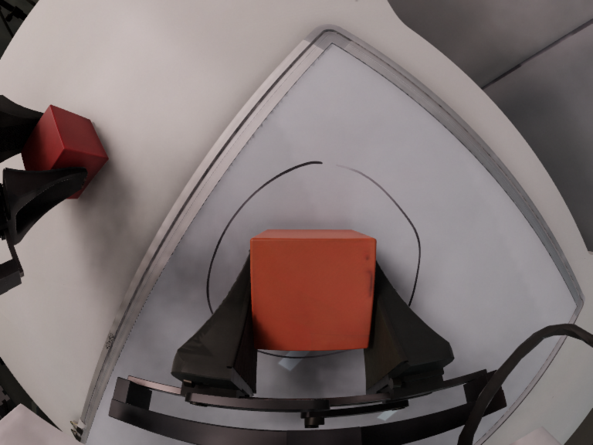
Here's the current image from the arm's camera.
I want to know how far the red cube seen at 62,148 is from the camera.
11.3 cm

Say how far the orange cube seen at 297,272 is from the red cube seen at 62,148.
16.4 cm

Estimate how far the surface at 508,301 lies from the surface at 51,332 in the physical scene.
44.2 cm

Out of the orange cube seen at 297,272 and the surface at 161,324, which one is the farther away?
the surface at 161,324

